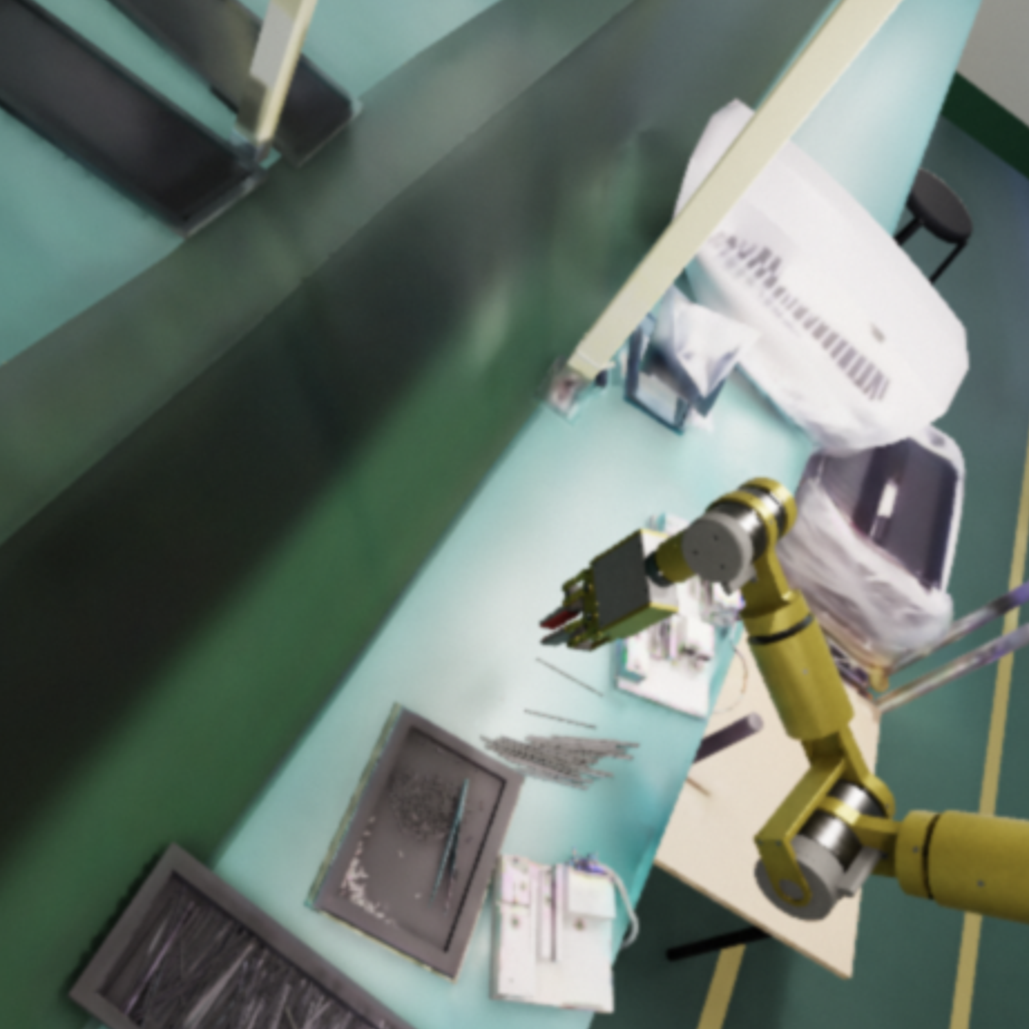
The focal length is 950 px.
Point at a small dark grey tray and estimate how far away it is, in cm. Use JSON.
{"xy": [409, 938], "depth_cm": 99.9}
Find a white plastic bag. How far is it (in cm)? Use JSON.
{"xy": [864, 353], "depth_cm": 170.7}
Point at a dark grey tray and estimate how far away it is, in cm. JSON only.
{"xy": [130, 135], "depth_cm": 132.6}
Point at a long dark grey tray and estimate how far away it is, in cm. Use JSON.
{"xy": [177, 858], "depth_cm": 92.3}
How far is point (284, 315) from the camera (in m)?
1.322
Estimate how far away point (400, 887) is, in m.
1.028
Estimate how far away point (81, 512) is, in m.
1.057
